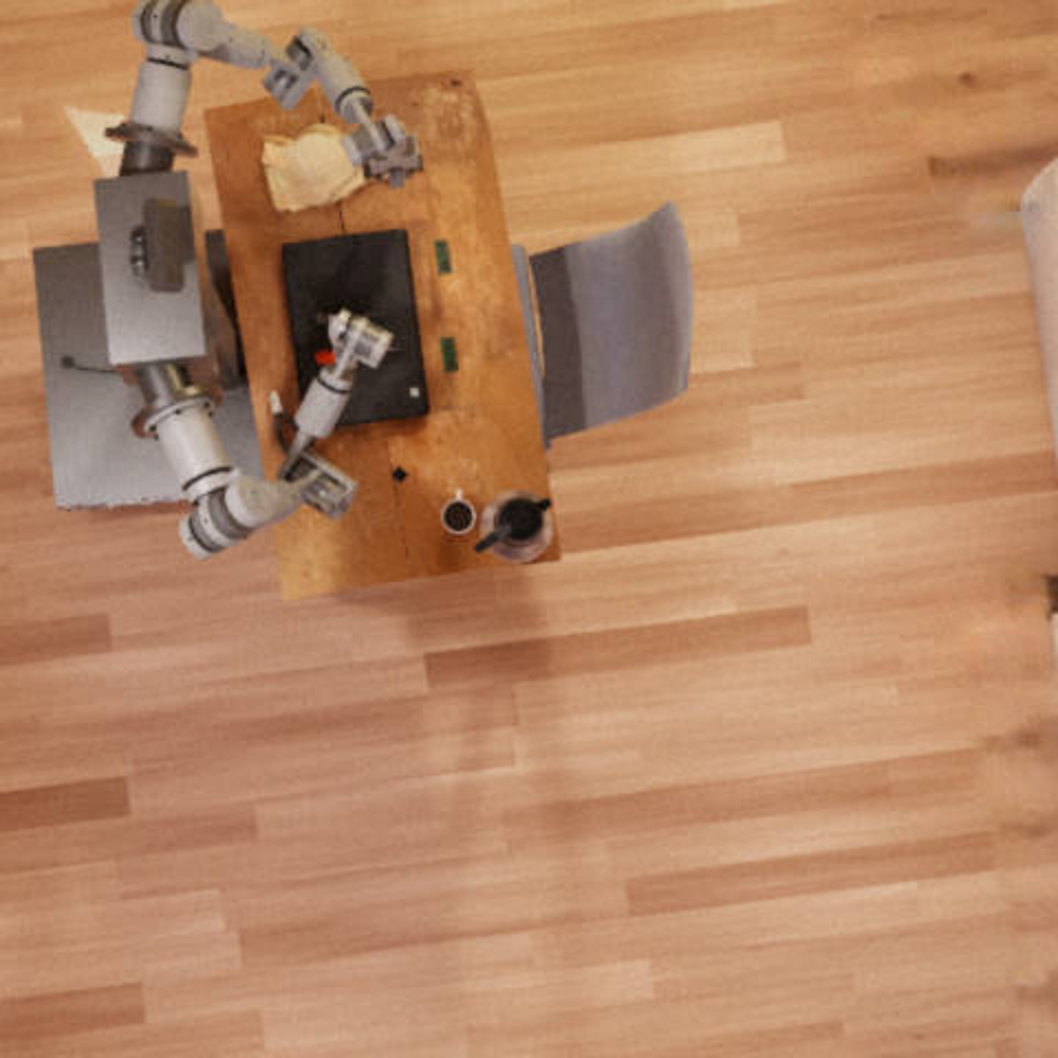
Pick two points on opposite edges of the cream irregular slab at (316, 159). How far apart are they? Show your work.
Physical size ≈ 15.9 cm
Endpoints: (308, 126), (327, 204)
Size in the image = √((327 − 308)² + (204 − 126)²) = 80 px
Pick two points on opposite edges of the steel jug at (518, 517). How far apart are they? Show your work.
Physical size ≈ 14.9 cm
Endpoints: (505, 562), (527, 492)
Size in the image = √((527 − 505)² + (562 − 492)²) = 73 px
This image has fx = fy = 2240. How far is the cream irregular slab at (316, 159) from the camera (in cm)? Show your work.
Depth = focal length × physical size ÷ size in the image = 2240 × 15.9 ÷ 80 = 445.2 cm
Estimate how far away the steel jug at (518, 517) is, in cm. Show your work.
Depth = focal length × physical size ÷ size in the image = 2240 × 14.9 ÷ 73 = 457.2 cm
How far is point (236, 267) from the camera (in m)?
4.500
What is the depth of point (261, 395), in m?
4.479
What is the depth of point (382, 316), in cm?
446.4
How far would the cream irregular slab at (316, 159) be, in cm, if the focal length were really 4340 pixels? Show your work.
Depth = focal length × physical size ÷ size in the image = 4340 × 15.9 ÷ 80 = 862.6 cm
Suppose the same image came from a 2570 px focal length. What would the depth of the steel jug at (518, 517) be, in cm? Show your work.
Depth = focal length × physical size ÷ size in the image = 2570 × 14.9 ÷ 73 = 524.6 cm
